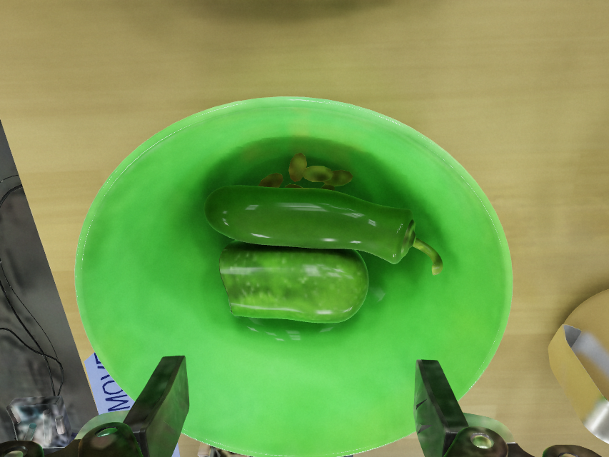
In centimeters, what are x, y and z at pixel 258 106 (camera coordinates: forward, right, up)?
(14.4, -1.4, 3.6)

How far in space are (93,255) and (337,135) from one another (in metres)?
0.10

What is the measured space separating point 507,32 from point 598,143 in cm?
6.9

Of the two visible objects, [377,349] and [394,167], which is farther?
[377,349]

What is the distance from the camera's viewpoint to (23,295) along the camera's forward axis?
1.19 meters

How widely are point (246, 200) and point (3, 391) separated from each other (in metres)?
1.45

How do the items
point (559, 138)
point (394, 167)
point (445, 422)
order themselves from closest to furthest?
point (445, 422)
point (394, 167)
point (559, 138)

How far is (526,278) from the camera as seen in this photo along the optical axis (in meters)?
0.25

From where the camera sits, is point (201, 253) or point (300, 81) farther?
point (201, 253)

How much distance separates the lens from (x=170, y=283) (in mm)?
222

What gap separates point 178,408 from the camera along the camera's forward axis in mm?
151

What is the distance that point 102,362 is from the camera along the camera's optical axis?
0.622 ft

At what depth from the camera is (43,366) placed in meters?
1.28

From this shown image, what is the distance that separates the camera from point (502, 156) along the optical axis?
22.0cm

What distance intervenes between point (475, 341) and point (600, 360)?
8.0 centimetres

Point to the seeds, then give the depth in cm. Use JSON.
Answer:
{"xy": [327, 176], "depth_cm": 21.9}

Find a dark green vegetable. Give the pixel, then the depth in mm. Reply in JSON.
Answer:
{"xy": [336, 214], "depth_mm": 198}

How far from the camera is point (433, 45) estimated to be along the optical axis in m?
0.20

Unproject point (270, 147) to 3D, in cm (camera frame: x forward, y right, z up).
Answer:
(20.9, -1.4, 3.5)
